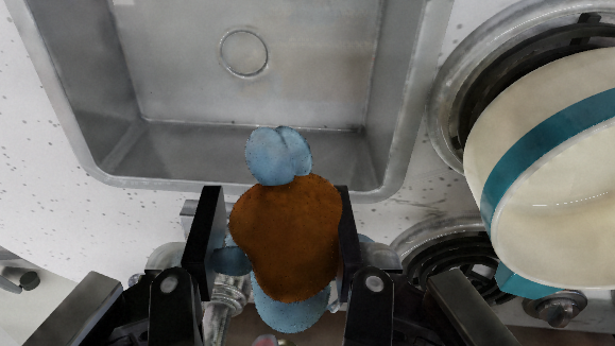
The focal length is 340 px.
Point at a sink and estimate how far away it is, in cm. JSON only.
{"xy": [267, 7], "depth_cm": 25.8}
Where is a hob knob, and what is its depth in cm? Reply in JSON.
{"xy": [559, 312], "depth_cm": 31.8}
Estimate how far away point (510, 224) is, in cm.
21.9
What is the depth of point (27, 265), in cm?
146.8
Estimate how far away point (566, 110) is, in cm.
14.5
